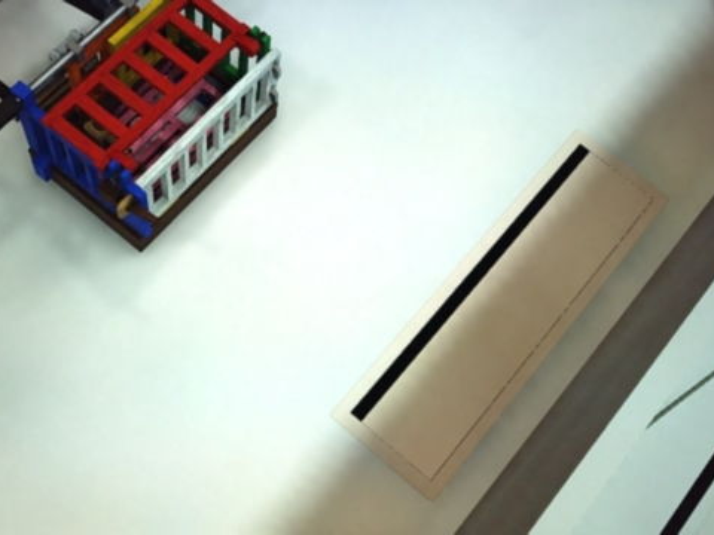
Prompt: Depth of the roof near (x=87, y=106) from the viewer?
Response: ~85.1 centimeters

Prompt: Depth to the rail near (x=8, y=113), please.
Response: ~83.1 centimeters

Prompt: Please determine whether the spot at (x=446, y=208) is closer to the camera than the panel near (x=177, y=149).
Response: no

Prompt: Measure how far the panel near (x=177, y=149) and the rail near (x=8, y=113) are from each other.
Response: ~14.2 centimeters

